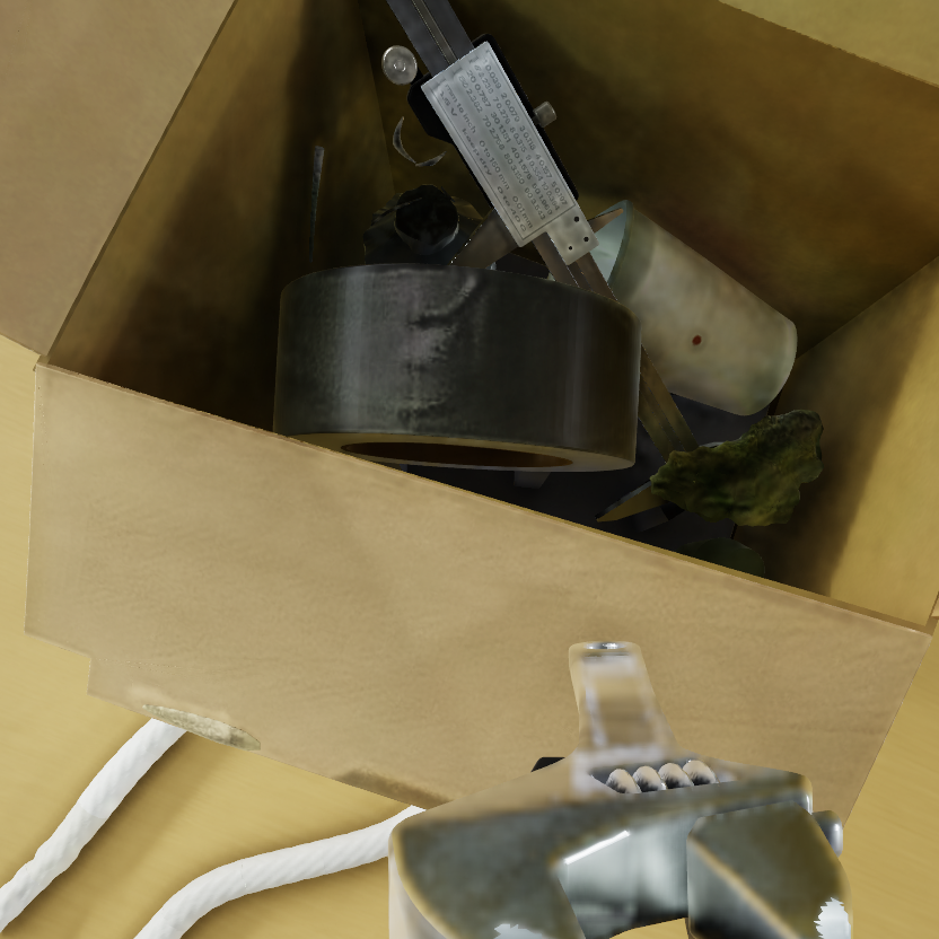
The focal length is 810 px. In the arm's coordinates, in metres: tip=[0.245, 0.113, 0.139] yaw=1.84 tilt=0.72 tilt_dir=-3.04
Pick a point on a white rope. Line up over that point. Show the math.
White rope: at (163, 922)
Spot straight below the gripper: (549, 690)
Error right in the picture ≈ -0.156 m
Error up in the picture ≈ -0.122 m
Picture right, in the arm's axes = (cos(yaw), sin(yaw)) = (cos(1.84), sin(1.84)) = (-0.266, 0.964)
Picture up, in the arm's axes = (-sin(yaw), cos(yaw)) = (-0.964, -0.266)
Move = error right × picture right + error up × picture up = -0.156 × (-0.266, 0.964) + (-0.122) × (-0.964, -0.266) = (0.159, -0.118) m
Goal = tip + move = (0.245, 0.113) + (0.159, -0.118) = (0.404, -0.005) m
Distance to move = √(0.159² + (-0.118)²) = 0.198 m
Already lined up (within 0.02 m)? 0.198 ≥ 0.02, so no
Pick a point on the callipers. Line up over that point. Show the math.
Callipers: at (525, 189)
Spot straight below the gripper: (549, 690)
Error right in the picture ≈ -0.005 m
Error up in the picture ≈ 0.164 m
Picture right, in the arm's axes = (cos(yaw), sin(yaw)) = (cos(1.84), sin(1.84)) = (-0.266, 0.964)
Picture up, in the arm's axes = (-sin(yaw), cos(yaw)) = (-0.964, -0.266)
Move = error right × picture right + error up × picture up = -0.005 × (-0.266, 0.964) + 0.164 × (-0.964, -0.266) = (-0.157, -0.048) m
Goal = tip + move = (0.245, 0.113) + (-0.157, -0.048) = (0.088, 0.065) m
Distance to move = √((-0.157)² + (-0.048)²) = 0.164 m
Already lined up (within 0.02 m)? 0.164 ≥ 0.02, so no
